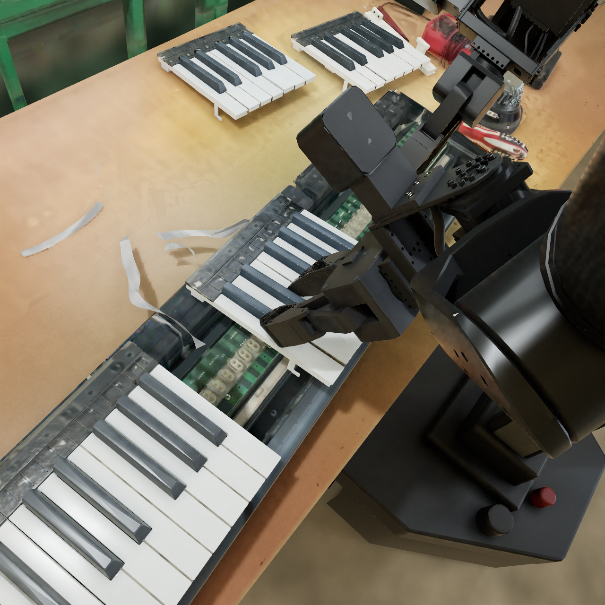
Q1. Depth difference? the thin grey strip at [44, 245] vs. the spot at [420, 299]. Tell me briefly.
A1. Roughly 0.337 m.

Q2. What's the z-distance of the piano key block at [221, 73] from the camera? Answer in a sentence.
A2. It's roughly 0.756 m from the lens.

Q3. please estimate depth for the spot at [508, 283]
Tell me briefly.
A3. 0.207 m, roughly.

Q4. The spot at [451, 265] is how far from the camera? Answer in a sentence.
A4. Its depth is about 0.258 m.

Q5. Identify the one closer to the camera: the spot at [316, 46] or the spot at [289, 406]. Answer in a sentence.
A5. Pretty sure it's the spot at [289, 406].

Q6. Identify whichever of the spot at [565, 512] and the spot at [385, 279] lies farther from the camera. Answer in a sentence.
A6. The spot at [565, 512] is the more distant one.

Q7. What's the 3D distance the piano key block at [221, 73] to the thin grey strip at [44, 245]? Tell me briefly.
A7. Straight line: 0.367 m.

